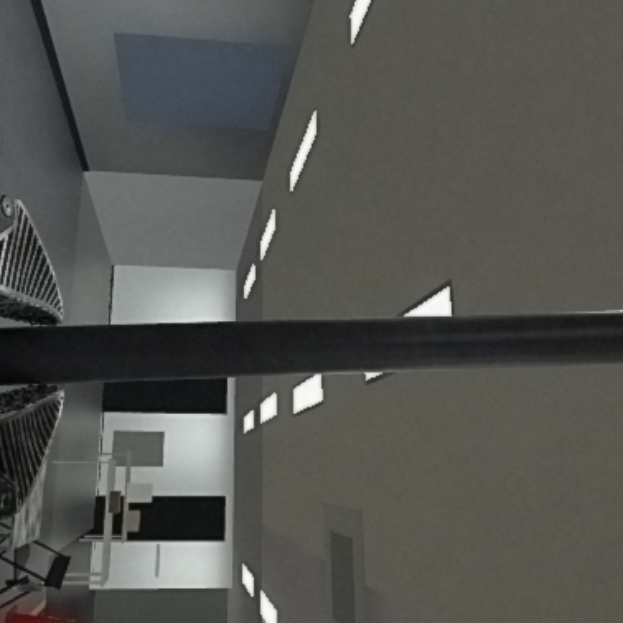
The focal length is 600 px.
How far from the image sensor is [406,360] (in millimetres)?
192

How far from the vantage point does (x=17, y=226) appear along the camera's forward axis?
0.154 m

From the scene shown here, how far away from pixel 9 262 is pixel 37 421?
0.049m

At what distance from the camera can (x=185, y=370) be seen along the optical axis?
17.9cm

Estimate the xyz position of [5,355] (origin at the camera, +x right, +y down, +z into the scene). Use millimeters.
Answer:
(-91, 13, 167)

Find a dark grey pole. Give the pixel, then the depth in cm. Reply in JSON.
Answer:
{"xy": [511, 330], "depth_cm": 19.8}

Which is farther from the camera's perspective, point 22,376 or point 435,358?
point 435,358

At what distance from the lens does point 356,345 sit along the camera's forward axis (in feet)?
0.615

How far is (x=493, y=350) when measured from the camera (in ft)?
0.643

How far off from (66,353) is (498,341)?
13.4 centimetres

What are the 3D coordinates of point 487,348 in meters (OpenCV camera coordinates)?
(0.054, 0.012, 0.195)

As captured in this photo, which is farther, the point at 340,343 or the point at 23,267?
the point at 340,343

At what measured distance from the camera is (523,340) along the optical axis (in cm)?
19.8

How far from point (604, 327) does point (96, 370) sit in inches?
6.35

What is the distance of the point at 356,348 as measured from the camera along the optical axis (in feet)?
0.615

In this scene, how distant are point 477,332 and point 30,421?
137 millimetres

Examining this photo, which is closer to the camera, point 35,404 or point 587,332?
point 35,404

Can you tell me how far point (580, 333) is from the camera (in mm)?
201
